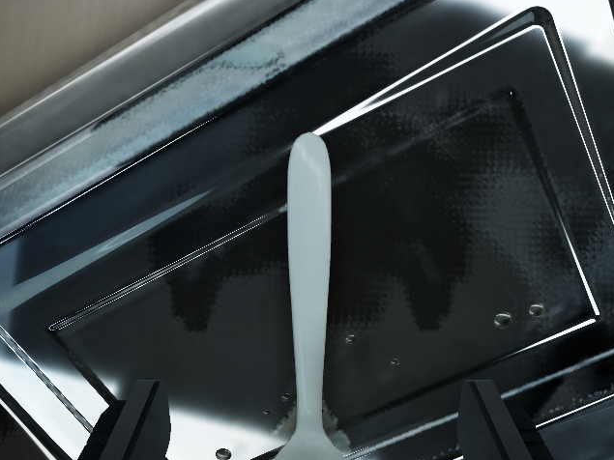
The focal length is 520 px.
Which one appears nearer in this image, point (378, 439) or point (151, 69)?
point (151, 69)

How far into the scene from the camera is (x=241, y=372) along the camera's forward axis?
17.1 cm

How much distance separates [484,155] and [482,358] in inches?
2.67

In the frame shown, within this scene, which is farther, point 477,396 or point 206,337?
point 206,337

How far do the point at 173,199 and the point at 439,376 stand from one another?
0.102m

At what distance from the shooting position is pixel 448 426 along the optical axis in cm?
18.0

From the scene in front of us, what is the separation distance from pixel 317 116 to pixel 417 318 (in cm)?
7.0

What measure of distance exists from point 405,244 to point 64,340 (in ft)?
0.366

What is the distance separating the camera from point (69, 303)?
0.526 feet

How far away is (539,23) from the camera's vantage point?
129 millimetres

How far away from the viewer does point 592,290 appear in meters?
0.158

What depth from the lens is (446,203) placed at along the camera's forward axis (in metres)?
0.148

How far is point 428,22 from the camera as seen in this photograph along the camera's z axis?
130mm

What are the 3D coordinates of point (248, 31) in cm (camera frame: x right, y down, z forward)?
(-1.3, -4.5, 11.7)

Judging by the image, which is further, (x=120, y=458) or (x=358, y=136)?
(x=358, y=136)

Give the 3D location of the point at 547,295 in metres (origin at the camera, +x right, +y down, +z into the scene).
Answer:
(0.074, 0.020, 0.160)

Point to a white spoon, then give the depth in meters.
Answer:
[315,253], 0.146 meters

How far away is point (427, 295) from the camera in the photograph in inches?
6.30
